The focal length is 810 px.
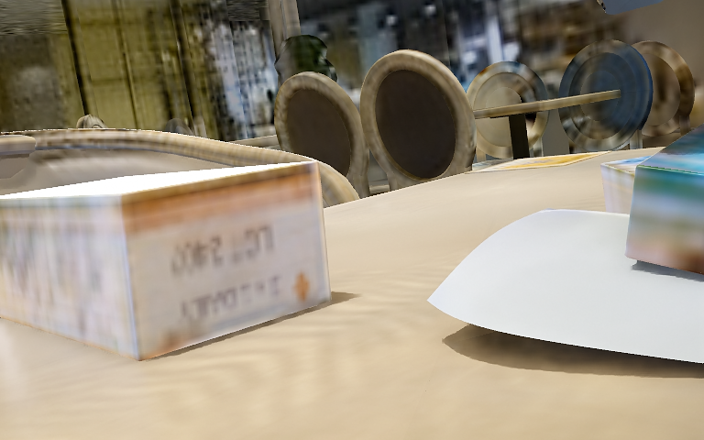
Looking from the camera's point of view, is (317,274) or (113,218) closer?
(113,218)

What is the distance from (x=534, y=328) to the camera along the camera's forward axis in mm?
188

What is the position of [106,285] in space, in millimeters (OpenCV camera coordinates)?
(-78, 21, 256)

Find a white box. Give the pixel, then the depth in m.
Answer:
[191, 277], 0.255 m

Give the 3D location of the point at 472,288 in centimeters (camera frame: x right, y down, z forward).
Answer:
(3.2, 1.8, 21.4)

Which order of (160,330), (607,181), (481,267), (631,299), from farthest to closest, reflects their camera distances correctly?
(607,181) > (160,330) > (481,267) > (631,299)

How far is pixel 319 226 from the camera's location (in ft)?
0.943

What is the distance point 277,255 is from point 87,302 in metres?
0.065

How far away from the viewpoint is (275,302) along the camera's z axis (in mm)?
276

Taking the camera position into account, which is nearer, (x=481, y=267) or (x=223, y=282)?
(x=481, y=267)

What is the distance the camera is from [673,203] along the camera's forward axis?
200mm

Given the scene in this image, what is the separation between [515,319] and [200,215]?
111 mm

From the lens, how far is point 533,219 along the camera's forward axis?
10.30 inches

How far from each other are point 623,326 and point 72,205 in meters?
0.179

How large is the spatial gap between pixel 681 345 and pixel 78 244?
190mm

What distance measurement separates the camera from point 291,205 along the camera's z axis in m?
0.280

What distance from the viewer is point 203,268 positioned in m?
0.258

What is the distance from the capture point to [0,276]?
13.58 inches
